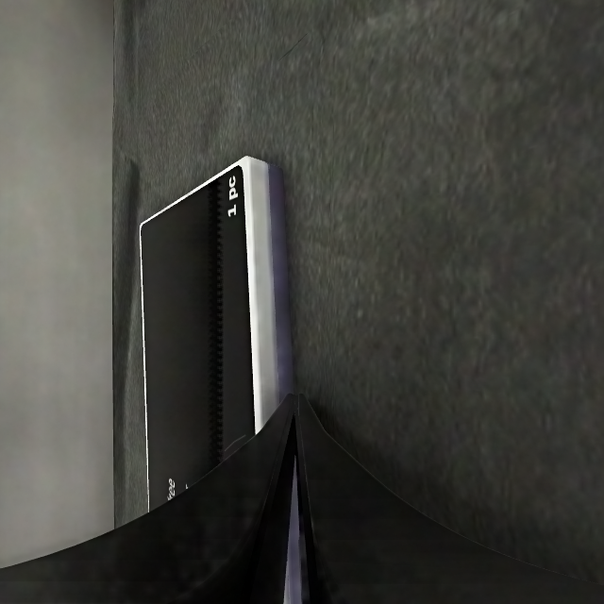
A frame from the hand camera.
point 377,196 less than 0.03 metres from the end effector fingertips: nope
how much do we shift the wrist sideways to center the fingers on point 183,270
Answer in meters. left by 0.05 metres
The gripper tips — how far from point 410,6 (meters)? approx. 0.12 metres
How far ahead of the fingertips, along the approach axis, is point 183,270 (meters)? approx. 0.06 metres
